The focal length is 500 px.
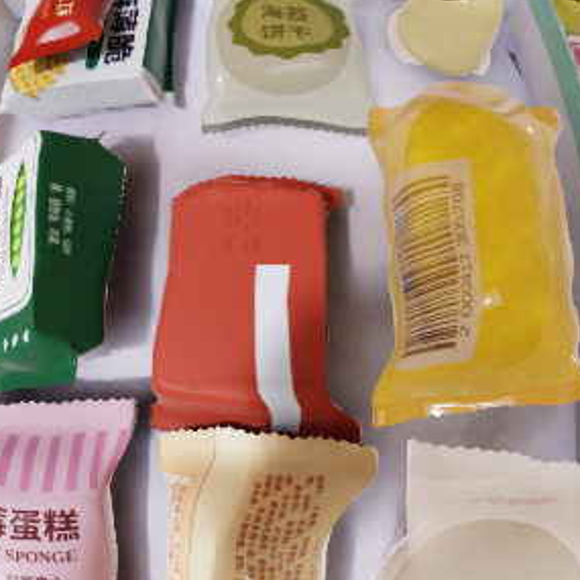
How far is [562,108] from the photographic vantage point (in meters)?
0.168

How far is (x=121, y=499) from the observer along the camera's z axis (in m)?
0.143

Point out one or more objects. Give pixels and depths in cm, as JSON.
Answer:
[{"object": "pale green cookie pack", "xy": [308, 41], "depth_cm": 15.7}, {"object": "translucent snack packet", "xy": [536, 546], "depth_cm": 9.0}, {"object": "yellow snack pack", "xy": [448, 159], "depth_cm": 12.4}, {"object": "pink cake pack", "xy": [11, 540], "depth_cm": 10.4}, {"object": "red snack pack", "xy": [210, 363], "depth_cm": 12.5}, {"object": "green snack pack", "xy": [55, 249], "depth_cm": 12.1}]

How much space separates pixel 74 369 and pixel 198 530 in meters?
0.053

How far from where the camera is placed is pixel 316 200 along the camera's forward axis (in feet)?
0.451

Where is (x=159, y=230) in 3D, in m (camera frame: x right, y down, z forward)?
(-0.043, -0.020, 0.163)

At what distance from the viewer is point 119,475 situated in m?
0.144

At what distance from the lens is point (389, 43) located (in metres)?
0.186

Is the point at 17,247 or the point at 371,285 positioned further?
the point at 371,285

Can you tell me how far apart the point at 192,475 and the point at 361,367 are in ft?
0.207

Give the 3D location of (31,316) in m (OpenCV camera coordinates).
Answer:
(-0.064, 0.005, 0.112)

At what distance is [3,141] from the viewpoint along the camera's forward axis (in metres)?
0.168

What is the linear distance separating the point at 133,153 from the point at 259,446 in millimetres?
110

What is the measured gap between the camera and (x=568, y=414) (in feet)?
0.518

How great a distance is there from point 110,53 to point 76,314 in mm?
90

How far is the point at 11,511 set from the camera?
0.350ft
